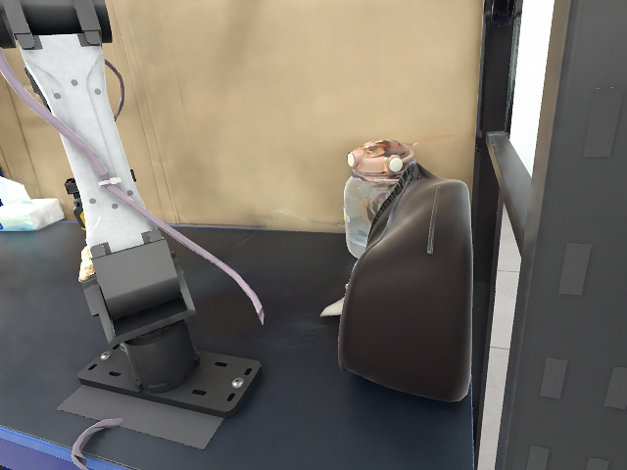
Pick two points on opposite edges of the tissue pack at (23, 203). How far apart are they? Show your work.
Real size ~ 13.7 cm
Edges: (3, 203), (59, 203)
Apparent size = 59 - 3 = 56 px
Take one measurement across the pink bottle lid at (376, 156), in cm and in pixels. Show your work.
Real size ~ 9.5 cm
Edges: (346, 156), (412, 156)
Apparent size = 412 - 346 = 66 px
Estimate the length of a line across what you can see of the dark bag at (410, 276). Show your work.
Real size ~ 10.2 cm
Edges: (352, 268), (473, 285)
Apparent size = sqrt((473 - 352)**2 + (285 - 268)**2) = 122 px
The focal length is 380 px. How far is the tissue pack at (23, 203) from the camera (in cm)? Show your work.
Depth = focal length * real size / apparent size = 380 * 13.7 / 56 = 93.0 cm
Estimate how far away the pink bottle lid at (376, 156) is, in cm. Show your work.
Depth = focal length * real size / apparent size = 380 * 9.5 / 66 = 54.7 cm
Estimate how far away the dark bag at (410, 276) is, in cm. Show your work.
Depth = focal length * real size / apparent size = 380 * 10.2 / 122 = 31.8 cm
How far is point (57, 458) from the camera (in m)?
0.37
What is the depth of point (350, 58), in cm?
62.3
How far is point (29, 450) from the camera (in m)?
0.38
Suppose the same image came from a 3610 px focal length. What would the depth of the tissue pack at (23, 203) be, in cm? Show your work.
Depth = focal length * real size / apparent size = 3610 * 13.7 / 56 = 883.2 cm
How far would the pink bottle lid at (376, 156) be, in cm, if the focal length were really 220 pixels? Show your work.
Depth = focal length * real size / apparent size = 220 * 9.5 / 66 = 31.7 cm
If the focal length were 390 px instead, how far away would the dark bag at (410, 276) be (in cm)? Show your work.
Depth = focal length * real size / apparent size = 390 * 10.2 / 122 = 32.6 cm
